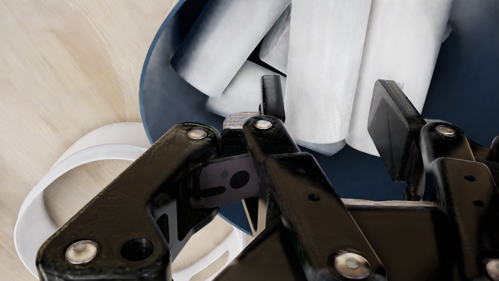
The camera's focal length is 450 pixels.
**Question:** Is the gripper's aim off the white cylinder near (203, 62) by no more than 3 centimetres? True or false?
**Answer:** false

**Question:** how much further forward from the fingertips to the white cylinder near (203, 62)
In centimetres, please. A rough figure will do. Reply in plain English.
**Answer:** 4 centimetres in the pointing direction.

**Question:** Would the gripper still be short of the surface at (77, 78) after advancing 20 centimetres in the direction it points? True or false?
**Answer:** false

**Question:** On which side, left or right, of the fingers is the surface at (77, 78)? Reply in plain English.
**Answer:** Left, as far as I can tell.

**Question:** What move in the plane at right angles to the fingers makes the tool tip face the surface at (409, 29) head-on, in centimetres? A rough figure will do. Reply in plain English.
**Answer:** Move 4 centimetres to the right and 2 centimetres up to align with the surface at (409, 29).

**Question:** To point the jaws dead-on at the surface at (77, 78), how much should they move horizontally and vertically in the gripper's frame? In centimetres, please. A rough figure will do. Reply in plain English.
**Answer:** The sideways and vertical offset from the gripper's axis to the surface at (77, 78) is 13 centimetres to the left and 3 centimetres down.

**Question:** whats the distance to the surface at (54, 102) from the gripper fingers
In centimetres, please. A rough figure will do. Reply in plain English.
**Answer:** About 18 centimetres from the surface at (54, 102).

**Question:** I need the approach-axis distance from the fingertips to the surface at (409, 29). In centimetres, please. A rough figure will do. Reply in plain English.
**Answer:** 2 centimetres ahead.

